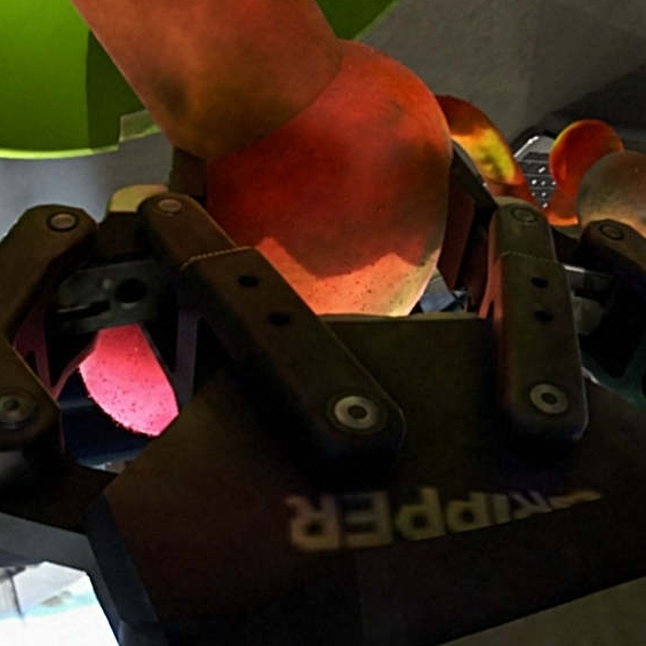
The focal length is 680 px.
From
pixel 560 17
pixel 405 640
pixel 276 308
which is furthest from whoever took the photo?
pixel 560 17

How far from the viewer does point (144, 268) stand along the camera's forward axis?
0.113m

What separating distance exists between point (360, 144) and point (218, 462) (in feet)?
0.246

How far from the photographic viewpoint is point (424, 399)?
0.294ft

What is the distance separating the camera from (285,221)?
129 millimetres

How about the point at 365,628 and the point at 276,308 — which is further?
the point at 276,308

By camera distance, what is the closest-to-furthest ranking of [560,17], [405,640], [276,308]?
[405,640] < [276,308] < [560,17]

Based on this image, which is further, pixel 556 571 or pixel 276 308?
pixel 276 308

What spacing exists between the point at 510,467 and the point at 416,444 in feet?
0.040

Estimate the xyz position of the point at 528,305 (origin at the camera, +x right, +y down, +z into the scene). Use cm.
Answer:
(3.0, -0.2, 9.8)

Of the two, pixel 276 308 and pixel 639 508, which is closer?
pixel 639 508

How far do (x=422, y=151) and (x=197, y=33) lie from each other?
0.052m

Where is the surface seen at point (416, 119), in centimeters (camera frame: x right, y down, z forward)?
(2.1, -4.1, 13.8)

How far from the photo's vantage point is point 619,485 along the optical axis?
0.265 ft

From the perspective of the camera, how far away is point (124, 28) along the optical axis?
115 millimetres

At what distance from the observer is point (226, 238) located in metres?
0.109

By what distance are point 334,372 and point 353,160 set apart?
0.197ft

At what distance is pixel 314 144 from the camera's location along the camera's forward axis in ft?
0.420

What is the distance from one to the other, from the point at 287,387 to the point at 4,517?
3.6cm

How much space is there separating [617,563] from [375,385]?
0.042 m

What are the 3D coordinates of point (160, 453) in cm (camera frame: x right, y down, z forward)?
(-1.8, 1.5, 7.6)

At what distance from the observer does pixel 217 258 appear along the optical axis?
0.096 m

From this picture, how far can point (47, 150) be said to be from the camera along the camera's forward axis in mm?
187
